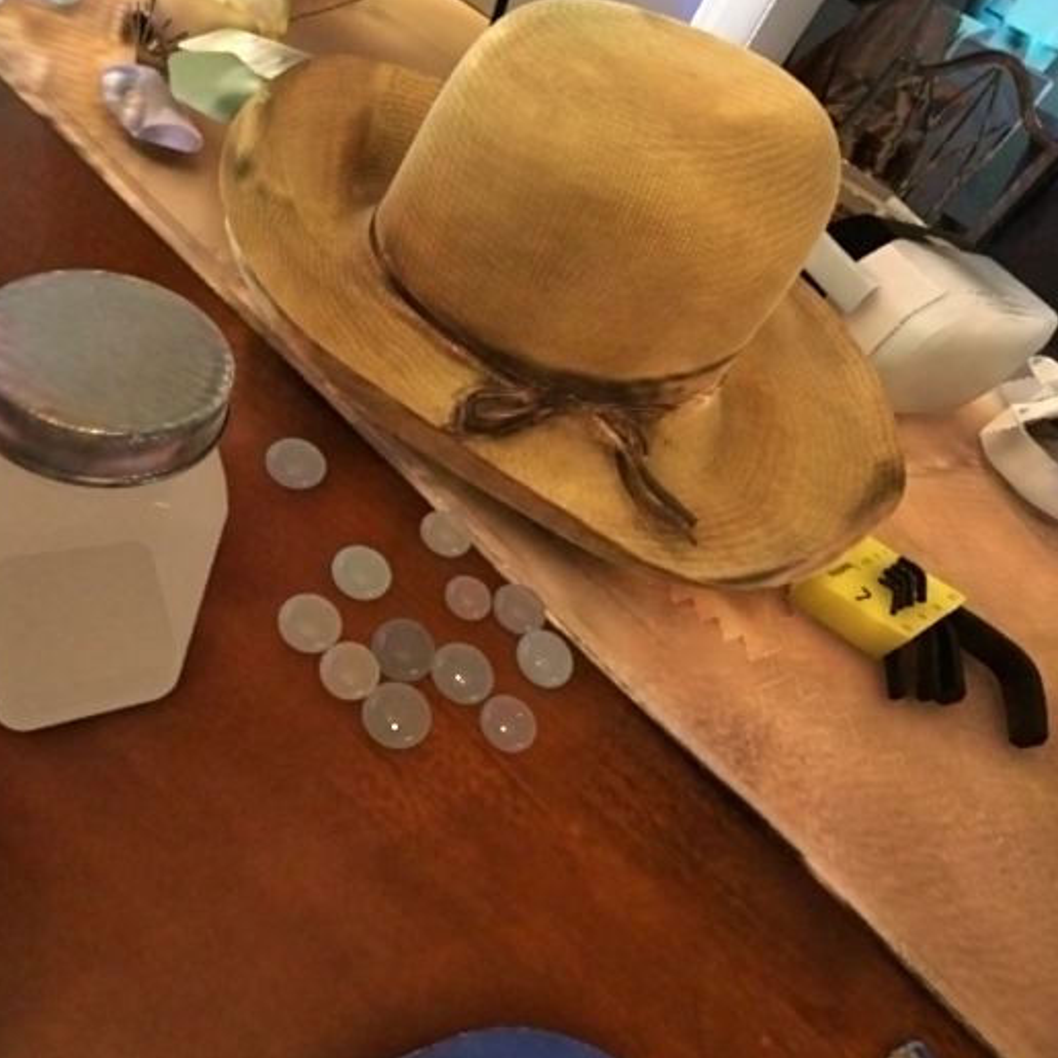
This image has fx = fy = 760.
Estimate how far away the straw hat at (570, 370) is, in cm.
27.8
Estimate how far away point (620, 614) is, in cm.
28.4
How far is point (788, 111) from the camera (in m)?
0.27
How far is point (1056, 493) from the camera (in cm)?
47.4
